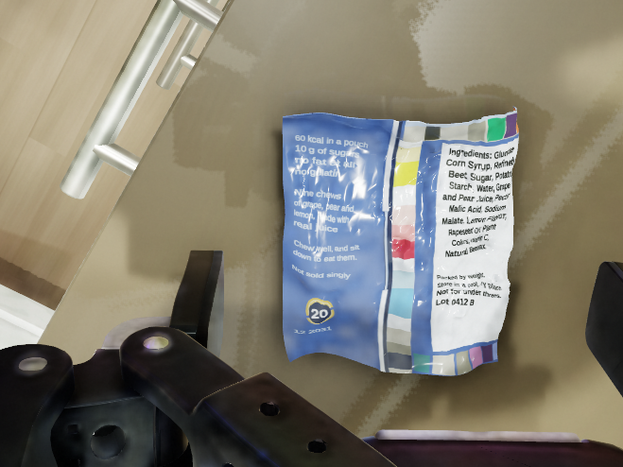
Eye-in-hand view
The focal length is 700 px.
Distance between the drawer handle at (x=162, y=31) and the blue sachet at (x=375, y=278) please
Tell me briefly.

That's roughly 156 mm.

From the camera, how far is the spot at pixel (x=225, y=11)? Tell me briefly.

It's roughly 174 mm from the lens.

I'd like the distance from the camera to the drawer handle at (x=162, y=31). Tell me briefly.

I'd say 287 mm.

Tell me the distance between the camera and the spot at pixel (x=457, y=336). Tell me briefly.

200 mm.

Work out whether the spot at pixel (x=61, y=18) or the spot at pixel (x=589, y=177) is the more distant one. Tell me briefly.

The spot at pixel (x=61, y=18) lies farther out.

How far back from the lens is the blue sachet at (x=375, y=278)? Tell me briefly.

Somewhere near 192 mm.

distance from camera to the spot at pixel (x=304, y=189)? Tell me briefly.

185 mm.

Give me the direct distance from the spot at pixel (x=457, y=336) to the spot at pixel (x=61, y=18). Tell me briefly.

Approximately 1006 mm.

